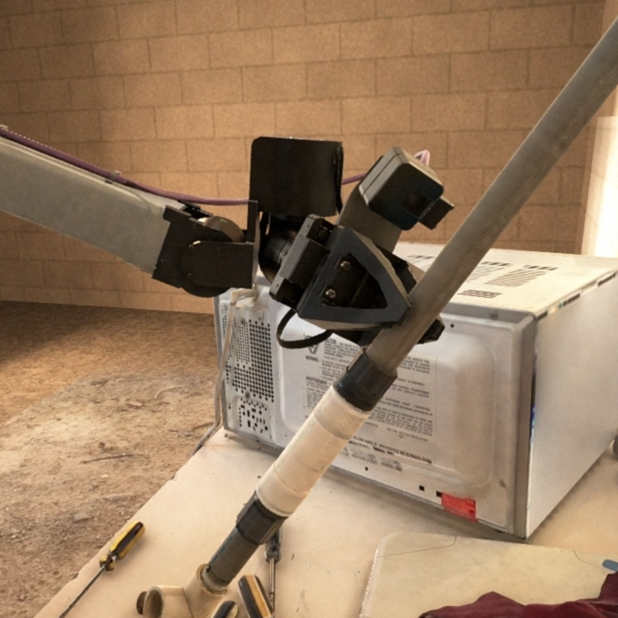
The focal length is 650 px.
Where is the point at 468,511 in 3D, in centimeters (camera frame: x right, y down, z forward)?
(17.3, 22.0, 71.0)

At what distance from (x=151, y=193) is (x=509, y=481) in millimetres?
453

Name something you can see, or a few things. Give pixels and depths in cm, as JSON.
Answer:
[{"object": "long grey pipe", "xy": [307, 466], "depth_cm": 41.2}, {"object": "cream elbow fitting", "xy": [170, 605], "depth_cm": 44.4}]

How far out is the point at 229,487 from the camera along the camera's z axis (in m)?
0.85

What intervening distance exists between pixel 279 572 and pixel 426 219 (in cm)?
42.1

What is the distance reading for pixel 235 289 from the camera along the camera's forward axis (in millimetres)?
892

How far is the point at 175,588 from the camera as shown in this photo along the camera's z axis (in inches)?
18.02

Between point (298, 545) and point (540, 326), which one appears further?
point (298, 545)

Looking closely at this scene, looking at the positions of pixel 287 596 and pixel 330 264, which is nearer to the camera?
pixel 330 264

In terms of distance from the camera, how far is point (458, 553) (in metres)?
0.66

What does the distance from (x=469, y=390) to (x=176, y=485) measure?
41.8 centimetres

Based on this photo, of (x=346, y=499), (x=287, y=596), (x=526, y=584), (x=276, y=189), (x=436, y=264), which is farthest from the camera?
(x=346, y=499)

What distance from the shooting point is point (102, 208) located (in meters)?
0.51

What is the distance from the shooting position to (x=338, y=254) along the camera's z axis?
0.43 meters

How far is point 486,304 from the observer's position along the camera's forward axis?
2.163 ft

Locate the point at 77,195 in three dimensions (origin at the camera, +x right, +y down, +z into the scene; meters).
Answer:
(-0.179, -0.088, 0.503)

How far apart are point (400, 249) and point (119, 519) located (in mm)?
1513

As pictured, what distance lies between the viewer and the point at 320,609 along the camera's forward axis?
62.7 centimetres
